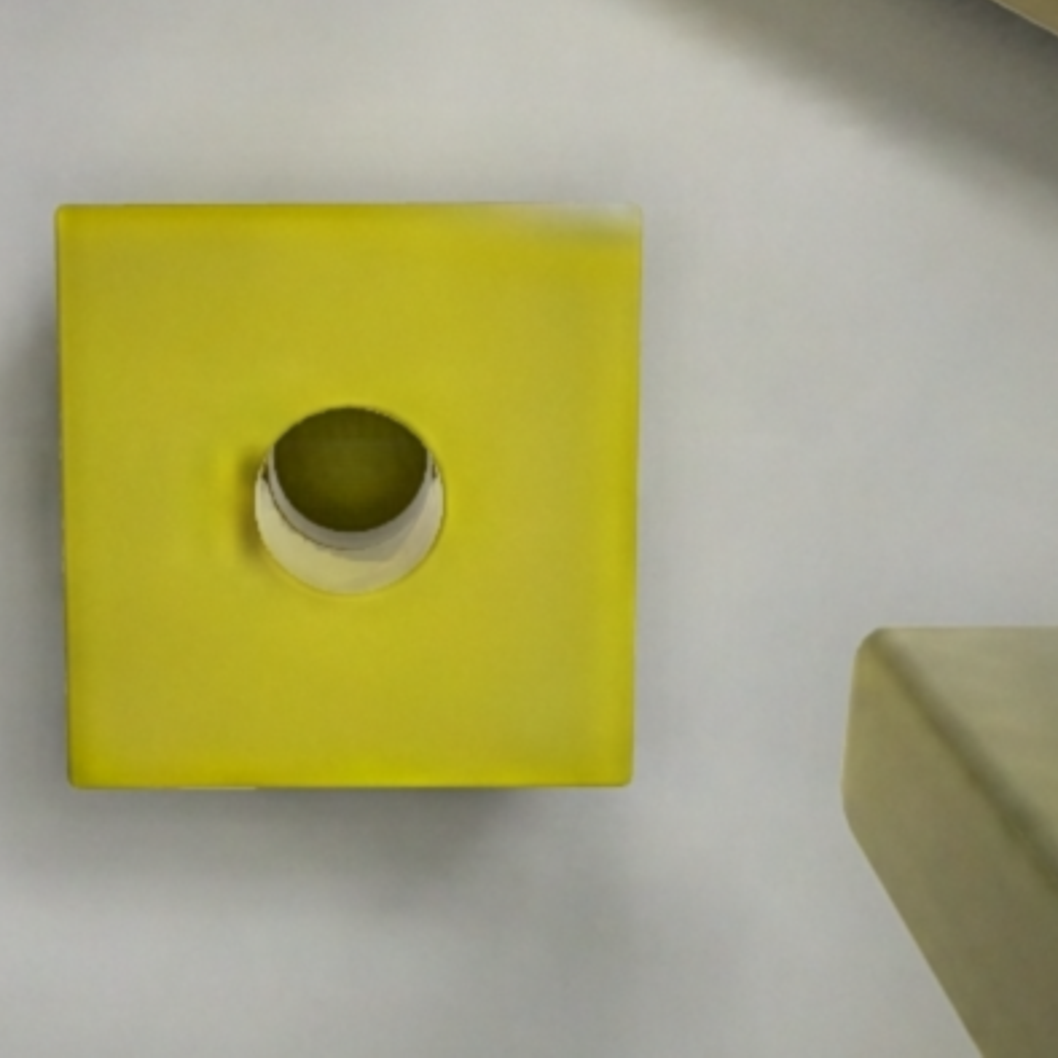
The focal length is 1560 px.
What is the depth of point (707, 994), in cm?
17.1
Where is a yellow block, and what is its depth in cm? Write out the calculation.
Location: (449, 651)
Opposite edges: (347, 204), (351, 786)
Size in pixels = √((351 − 347)² + (786 − 204)²) = 582 px
True size ≈ 5.1 cm
Depth = focal length × true size ÷ size in pixels = 1560 × 5.1 ÷ 582 = 13.7 cm
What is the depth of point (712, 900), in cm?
17.0
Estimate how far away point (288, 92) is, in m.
0.161
